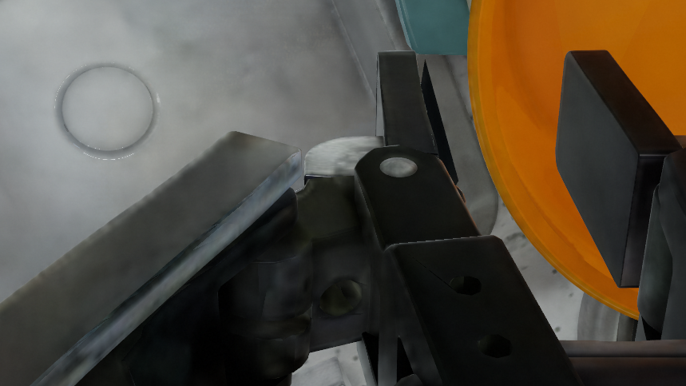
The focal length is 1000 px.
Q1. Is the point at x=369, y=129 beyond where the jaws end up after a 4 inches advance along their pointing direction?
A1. yes

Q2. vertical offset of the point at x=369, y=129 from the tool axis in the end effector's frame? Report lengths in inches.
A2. 4.9 inches down

